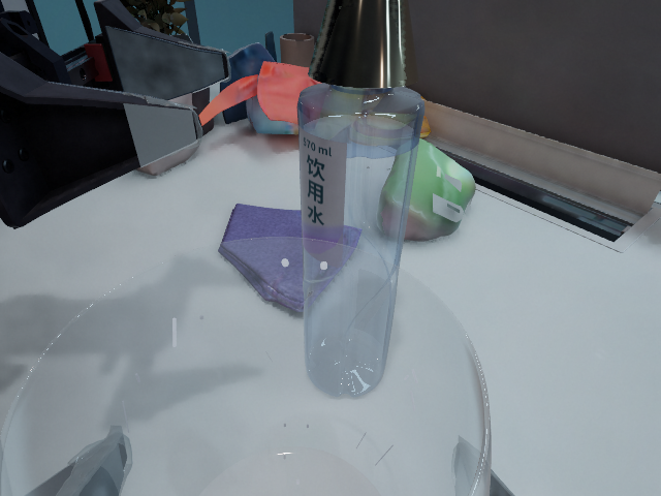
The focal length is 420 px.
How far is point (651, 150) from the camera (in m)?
0.519
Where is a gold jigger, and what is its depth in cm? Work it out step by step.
Pixel: (345, 51)
Opposite edges: (315, 44), (414, 44)
Apparent span = 414 − 315 = 99 px
True span ≈ 4.3 cm
Distance = focal length × true span ÷ apparent span = 420 × 4.3 ÷ 99 = 18.2 cm
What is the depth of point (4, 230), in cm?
46.5
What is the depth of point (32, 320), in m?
0.357
